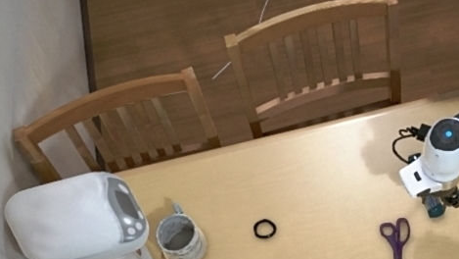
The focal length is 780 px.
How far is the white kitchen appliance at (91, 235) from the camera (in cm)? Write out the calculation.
Actual size: about 26.2 cm
Edge pixels: (24, 254), (146, 220)
Size in pixels = sqrt((146 - 24)^2 + (254 - 220)^2) = 127 px
Depth = focal length * actual size / size in pixels = 780 * 26.2 / 127 = 160.9 cm
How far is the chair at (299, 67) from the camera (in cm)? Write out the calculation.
Actual size: about 47.0 cm
Edge pixels: (236, 83), (400, 44)
Size in pixels = sqrt((400 - 236)^2 + (83 - 44)^2) = 169 px
Depth = focal length * actual size / size in pixels = 780 * 47.0 / 169 = 216.9 cm
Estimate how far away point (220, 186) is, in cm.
194.9
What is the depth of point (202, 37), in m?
3.11
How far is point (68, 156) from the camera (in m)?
2.41
